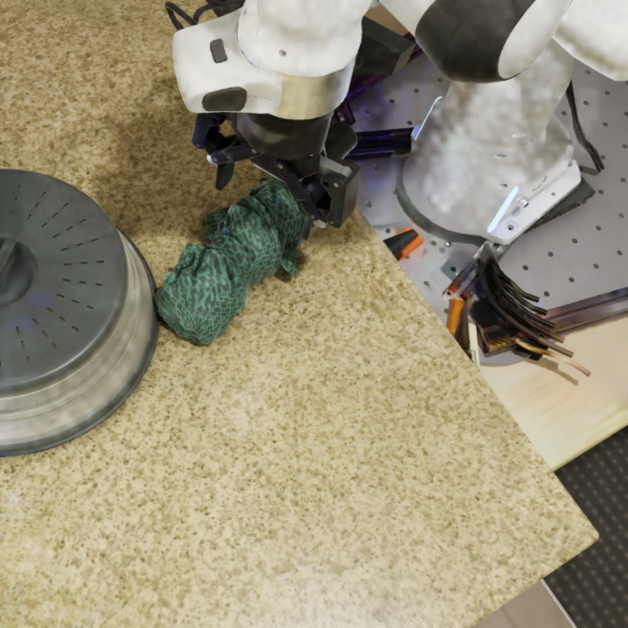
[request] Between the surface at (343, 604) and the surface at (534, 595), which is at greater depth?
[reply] surface at (534, 595)
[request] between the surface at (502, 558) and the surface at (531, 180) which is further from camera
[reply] surface at (531, 180)
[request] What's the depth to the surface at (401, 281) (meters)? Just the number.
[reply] 0.916
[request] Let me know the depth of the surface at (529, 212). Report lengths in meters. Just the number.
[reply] 1.093
